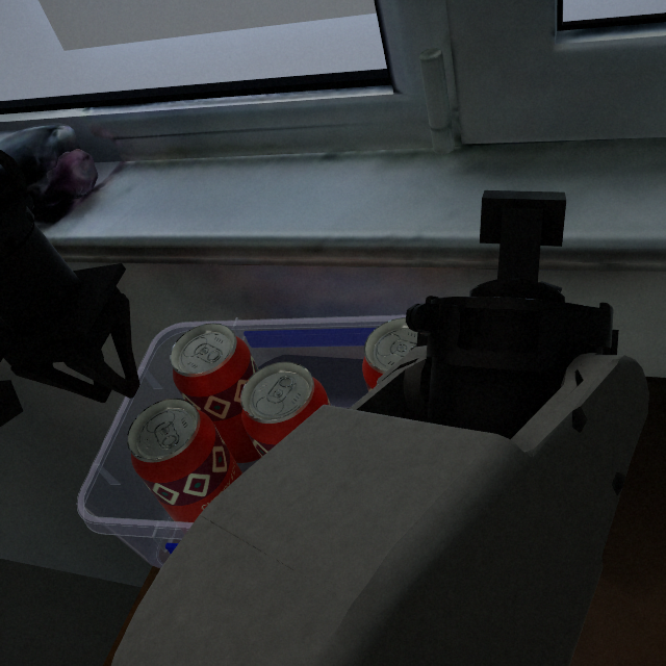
farther from camera (the surface at (599, 484) vs the surface at (206, 487)) - The surface at (206, 487)
farther from camera (the surface at (555, 529) vs the surface at (659, 410)) - The surface at (659, 410)
farther from camera (the surface at (589, 323) vs the surface at (533, 646)) - The surface at (589, 323)
camera depth of the surface at (225, 575) - 200 mm
